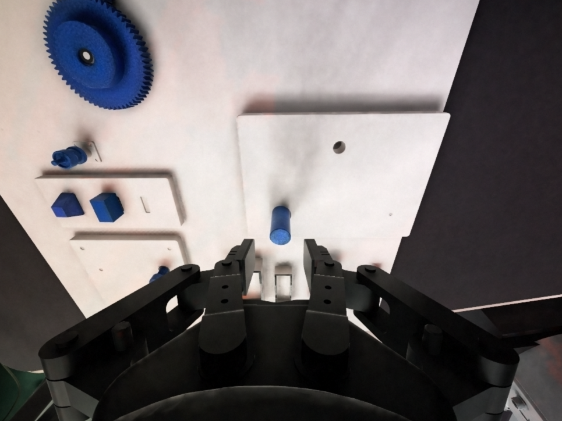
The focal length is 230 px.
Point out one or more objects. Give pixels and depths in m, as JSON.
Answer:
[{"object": "blue cylinder", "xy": [280, 234], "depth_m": 0.167}, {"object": "blue rectangular block", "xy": [102, 208], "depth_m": 0.186}]

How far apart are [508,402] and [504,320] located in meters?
0.176

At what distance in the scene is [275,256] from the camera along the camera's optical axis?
0.240 metres

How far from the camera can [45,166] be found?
0.636 ft

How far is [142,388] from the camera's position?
5.2 centimetres

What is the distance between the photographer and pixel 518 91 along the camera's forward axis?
0.558 ft

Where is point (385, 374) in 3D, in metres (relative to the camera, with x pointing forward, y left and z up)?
(0.056, -0.026, -0.041)

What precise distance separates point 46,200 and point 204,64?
18.8 centimetres

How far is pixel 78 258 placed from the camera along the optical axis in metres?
0.244

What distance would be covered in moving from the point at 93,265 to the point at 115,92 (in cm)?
18.4

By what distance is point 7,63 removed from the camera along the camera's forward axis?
0.518 ft

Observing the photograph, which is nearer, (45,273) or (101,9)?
(101,9)

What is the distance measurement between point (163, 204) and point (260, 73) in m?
0.135

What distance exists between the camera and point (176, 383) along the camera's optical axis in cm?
5.3

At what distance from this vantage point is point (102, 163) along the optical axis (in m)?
0.192

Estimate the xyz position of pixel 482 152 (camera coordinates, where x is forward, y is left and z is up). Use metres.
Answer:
(0.192, -0.169, 0.049)

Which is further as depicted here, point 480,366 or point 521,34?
point 521,34

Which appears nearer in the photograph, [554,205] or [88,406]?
[88,406]
